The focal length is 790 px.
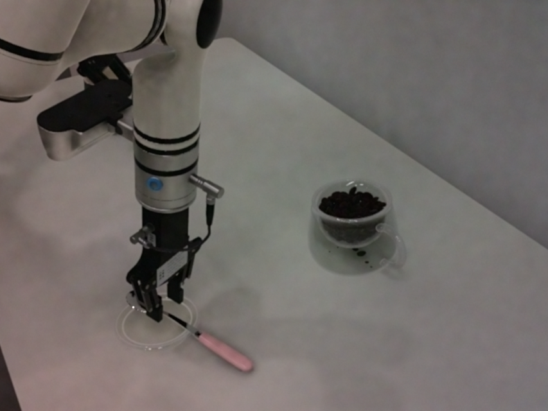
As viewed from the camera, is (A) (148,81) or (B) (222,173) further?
(B) (222,173)

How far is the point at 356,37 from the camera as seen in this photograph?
3.941 ft

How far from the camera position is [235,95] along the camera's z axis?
4.461 feet

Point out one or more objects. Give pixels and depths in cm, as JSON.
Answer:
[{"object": "spoon", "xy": [232, 357], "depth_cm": 79.5}, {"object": "glass", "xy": [342, 251], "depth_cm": 88.0}]

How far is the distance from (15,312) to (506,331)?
0.541m

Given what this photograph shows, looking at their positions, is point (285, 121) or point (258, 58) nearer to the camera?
point (285, 121)

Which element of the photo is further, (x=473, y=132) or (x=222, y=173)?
(x=222, y=173)

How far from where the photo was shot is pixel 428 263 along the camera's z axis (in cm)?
92.2

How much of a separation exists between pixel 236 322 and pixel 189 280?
0.099 m

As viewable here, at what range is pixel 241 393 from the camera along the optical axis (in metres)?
0.771

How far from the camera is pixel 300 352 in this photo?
812 millimetres

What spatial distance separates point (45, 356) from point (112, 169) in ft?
1.305

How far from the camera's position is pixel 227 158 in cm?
117.3

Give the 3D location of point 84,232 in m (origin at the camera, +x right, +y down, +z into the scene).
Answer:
(-0.248, 0.035, 1.034)

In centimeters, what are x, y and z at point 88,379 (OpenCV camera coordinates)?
(-18.8, 17.7, 80.2)

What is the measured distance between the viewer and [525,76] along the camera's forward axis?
0.900 m

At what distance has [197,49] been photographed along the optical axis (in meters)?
0.602

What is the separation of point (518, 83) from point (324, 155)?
12.79 inches
